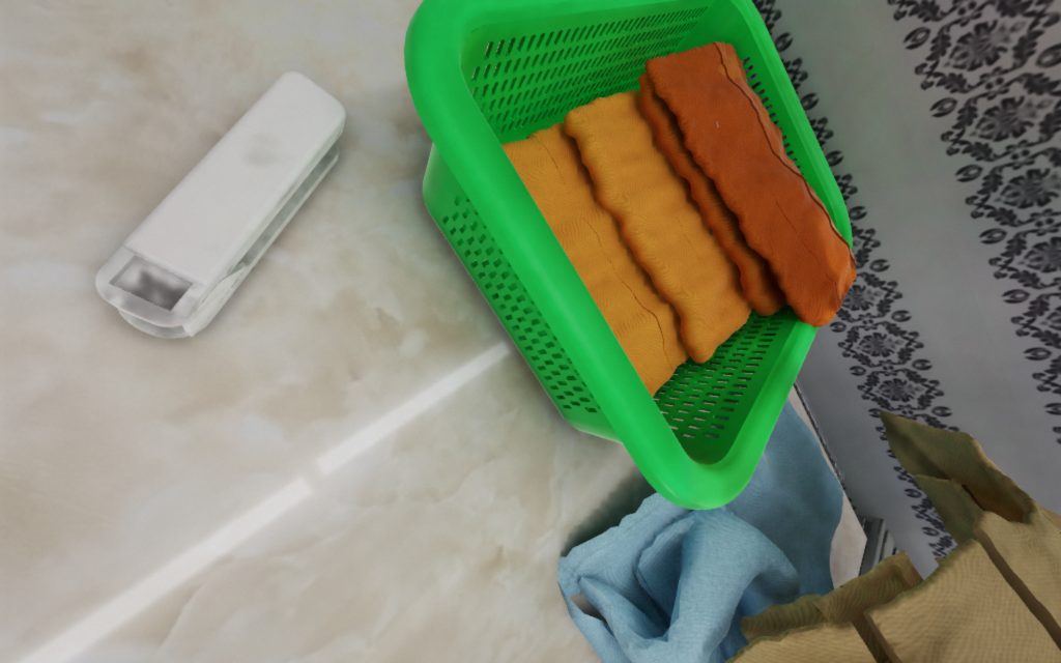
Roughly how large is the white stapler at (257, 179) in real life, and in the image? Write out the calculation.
Real span ≈ 12.2 cm
Edges: (130, 323), (331, 96)
Span in the image = √((331 − 130)² + (323 − 96)²) = 303 px
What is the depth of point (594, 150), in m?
0.254
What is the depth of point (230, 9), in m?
0.203
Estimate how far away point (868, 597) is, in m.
0.228
